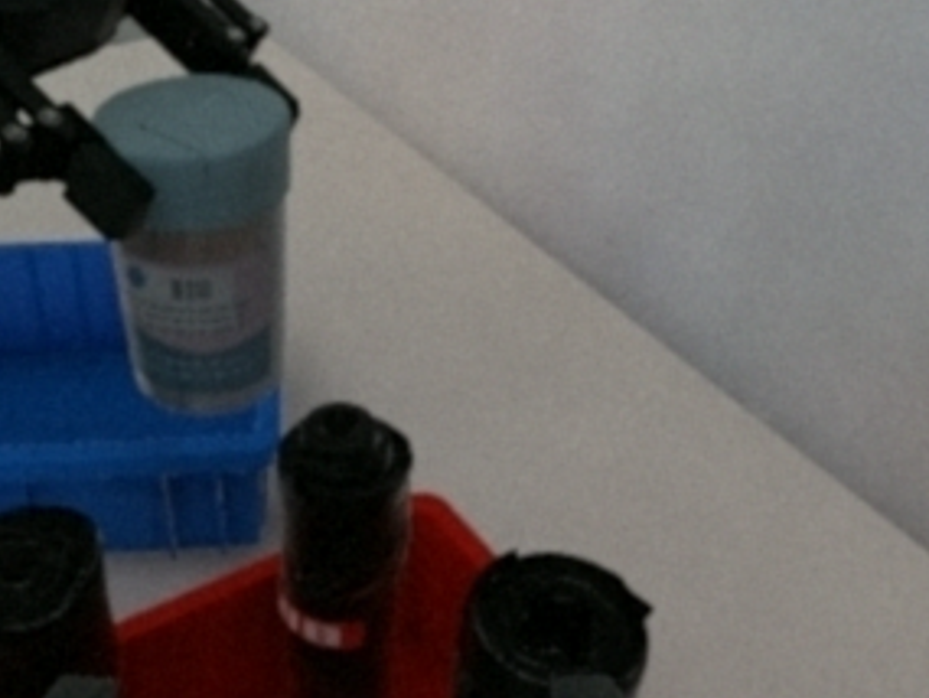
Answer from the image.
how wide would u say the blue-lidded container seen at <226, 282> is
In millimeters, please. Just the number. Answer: 42
